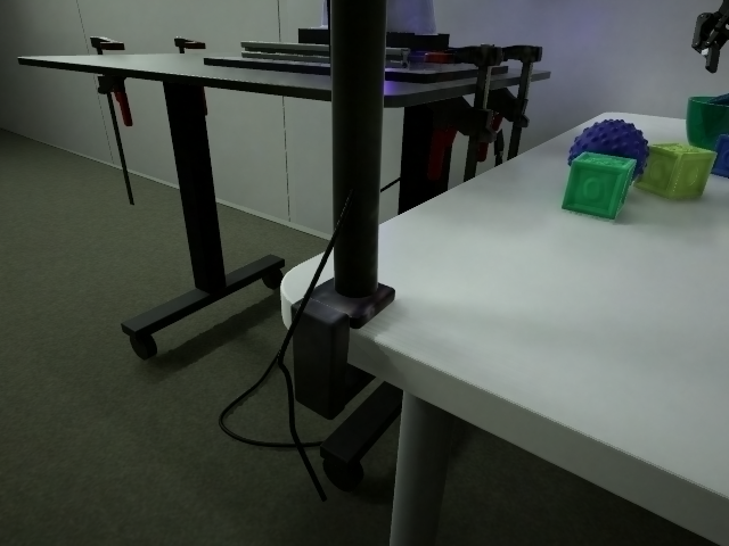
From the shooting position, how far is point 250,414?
108.9cm

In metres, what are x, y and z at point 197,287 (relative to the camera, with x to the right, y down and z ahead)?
(-0.488, 0.042, 1.377)

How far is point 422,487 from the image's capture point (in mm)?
427

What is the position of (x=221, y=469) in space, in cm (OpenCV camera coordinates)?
(-29.0, 39.8, 95.3)

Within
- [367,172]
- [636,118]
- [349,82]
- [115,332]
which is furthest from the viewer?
[115,332]

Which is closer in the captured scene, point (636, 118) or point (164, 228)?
point (636, 118)

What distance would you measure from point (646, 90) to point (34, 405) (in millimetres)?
1646

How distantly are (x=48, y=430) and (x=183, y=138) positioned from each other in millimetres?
732

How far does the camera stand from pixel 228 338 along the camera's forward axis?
1.35 meters

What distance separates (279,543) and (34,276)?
136.7 cm

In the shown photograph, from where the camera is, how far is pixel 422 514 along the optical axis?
44.4 cm

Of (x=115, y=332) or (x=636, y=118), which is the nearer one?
(x=636, y=118)

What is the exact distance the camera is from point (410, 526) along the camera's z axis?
1.491ft

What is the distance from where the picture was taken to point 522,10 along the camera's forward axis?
125.6cm

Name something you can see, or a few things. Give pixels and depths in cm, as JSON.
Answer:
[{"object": "light green cube", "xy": [672, 164], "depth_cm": 54.7}]

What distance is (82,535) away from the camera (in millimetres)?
822

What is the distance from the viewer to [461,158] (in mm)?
1512

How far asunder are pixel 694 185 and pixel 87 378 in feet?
4.29
